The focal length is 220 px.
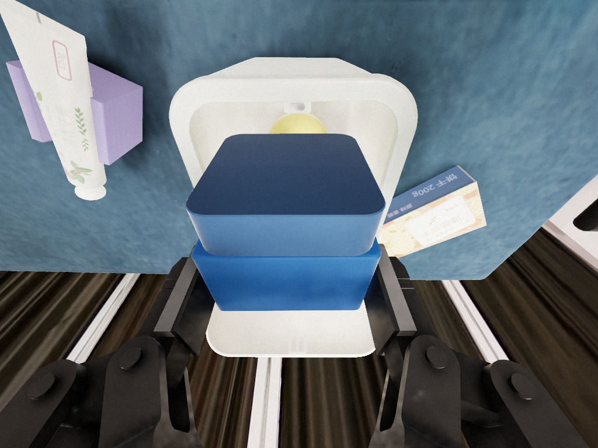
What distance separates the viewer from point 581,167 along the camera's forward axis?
1.061ft

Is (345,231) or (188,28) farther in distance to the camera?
(188,28)

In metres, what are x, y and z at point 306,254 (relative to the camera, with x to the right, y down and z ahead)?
(0.002, 0.010, 0.072)

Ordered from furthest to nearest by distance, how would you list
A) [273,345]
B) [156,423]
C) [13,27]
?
[13,27], [273,345], [156,423]

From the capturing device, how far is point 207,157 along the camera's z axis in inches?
6.80

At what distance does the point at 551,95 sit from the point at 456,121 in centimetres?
10.3

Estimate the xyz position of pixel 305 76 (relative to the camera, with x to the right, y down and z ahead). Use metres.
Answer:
(0.003, -0.075, 0.112)

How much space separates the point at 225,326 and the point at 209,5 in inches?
11.43

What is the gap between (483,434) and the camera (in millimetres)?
62

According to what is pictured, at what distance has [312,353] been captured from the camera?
14.1 centimetres

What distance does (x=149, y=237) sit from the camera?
1.416ft

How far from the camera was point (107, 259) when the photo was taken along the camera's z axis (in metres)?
0.478

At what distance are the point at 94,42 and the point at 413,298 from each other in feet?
1.209

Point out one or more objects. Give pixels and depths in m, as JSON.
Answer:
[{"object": "purple holder", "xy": [113, 125], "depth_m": 0.231}, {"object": "blue block", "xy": [302, 216], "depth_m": 0.061}, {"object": "white tube", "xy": [52, 75], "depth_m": 0.187}]

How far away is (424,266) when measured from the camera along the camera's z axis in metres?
0.488

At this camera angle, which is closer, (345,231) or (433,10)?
(345,231)

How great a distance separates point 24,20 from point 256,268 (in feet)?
0.889

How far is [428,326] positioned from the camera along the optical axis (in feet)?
0.227
